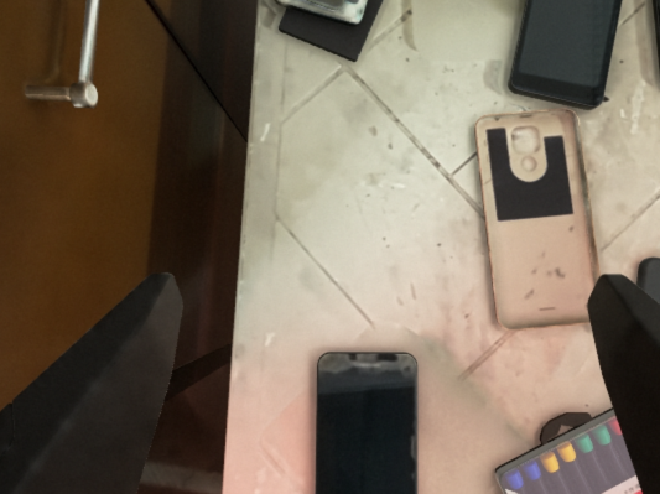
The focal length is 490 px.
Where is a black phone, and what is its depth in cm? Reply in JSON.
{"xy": [576, 50], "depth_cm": 37.3}
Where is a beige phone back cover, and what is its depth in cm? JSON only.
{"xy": [523, 243], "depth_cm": 36.9}
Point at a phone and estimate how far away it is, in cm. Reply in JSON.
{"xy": [378, 389], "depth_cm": 35.1}
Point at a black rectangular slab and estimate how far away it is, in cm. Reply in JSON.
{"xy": [342, 43], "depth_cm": 37.6}
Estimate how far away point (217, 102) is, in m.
0.596
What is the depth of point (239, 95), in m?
0.706
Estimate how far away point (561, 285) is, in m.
0.367
